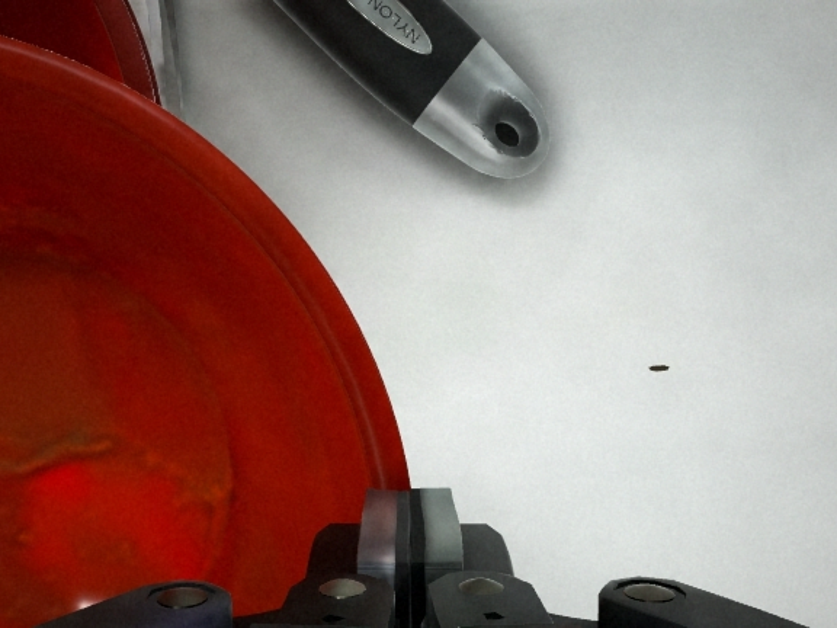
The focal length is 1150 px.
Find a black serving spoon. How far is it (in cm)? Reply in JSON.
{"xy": [443, 54], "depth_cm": 28.4}
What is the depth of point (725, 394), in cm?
31.7
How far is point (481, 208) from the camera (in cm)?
31.2
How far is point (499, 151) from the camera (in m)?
0.29
